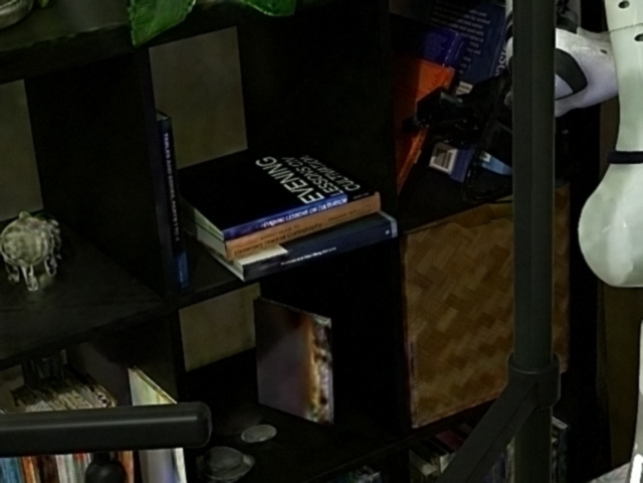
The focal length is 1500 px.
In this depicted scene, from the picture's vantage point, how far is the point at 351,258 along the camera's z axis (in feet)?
7.225

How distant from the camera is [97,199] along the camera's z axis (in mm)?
2020

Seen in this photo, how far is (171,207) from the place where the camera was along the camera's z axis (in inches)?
74.85

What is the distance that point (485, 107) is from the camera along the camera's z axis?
2.035m

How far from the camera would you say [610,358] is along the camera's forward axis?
2962 millimetres

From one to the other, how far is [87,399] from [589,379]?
852 mm

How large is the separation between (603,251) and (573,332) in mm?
983

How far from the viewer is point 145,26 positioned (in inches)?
68.84

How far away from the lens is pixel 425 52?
2.209 meters

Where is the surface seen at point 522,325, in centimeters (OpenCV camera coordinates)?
(17.8, 7.4, 132.6)

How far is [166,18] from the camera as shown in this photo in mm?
1757

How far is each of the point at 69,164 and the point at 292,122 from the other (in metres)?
0.352

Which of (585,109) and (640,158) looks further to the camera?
(585,109)

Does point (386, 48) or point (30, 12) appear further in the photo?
point (386, 48)

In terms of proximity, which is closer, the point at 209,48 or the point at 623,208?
the point at 623,208

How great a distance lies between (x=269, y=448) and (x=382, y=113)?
55.0cm

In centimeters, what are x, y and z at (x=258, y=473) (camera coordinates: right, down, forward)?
(-9.1, 33.6, 218.1)
